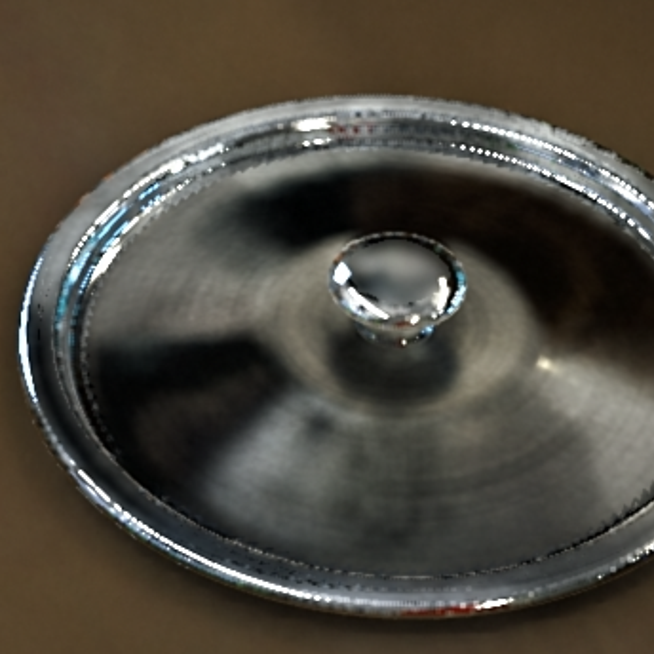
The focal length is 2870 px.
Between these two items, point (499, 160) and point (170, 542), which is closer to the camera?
point (170, 542)

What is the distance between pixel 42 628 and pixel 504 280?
0.266 ft

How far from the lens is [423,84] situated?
1.369 ft

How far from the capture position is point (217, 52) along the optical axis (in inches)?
16.58

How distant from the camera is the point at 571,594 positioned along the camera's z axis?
34.1 centimetres

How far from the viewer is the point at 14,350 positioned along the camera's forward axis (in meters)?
0.373

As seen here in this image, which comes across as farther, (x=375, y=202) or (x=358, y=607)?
(x=375, y=202)

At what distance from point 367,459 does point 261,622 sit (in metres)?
0.027

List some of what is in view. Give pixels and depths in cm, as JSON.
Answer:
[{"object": "steel pot lid", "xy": [181, 324], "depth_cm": 37.3}]

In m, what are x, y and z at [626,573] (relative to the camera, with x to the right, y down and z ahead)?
(0.036, 0.030, 0.348)

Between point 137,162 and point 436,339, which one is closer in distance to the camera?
point 436,339

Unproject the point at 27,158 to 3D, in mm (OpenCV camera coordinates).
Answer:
(-42, -24, 402)

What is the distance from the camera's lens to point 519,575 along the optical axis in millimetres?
341

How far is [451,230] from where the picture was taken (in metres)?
0.387

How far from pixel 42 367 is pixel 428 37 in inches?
3.69

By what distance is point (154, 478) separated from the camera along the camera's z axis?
35.5 centimetres

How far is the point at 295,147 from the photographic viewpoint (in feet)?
1.323

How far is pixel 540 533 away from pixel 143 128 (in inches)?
3.71
